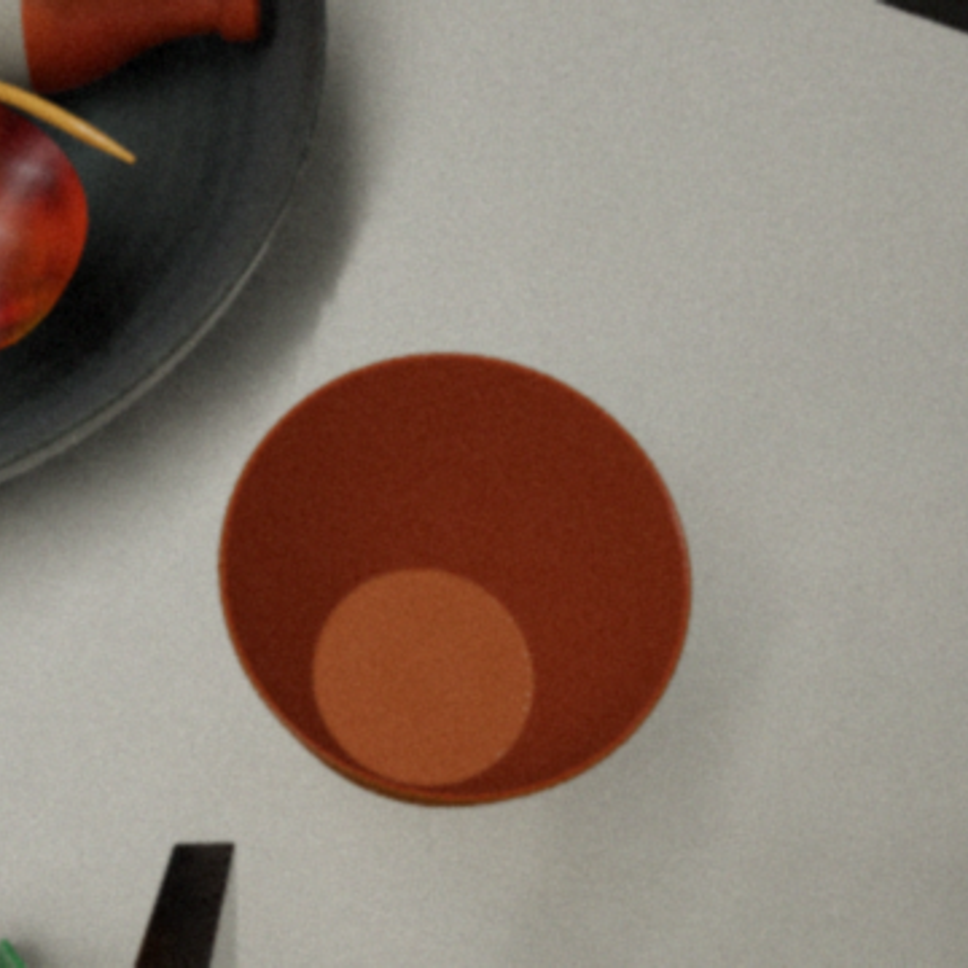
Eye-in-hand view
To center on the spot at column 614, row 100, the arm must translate right.
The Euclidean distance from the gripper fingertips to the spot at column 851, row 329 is 20.6 centimeters.
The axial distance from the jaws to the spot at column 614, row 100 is 21.0 centimeters.
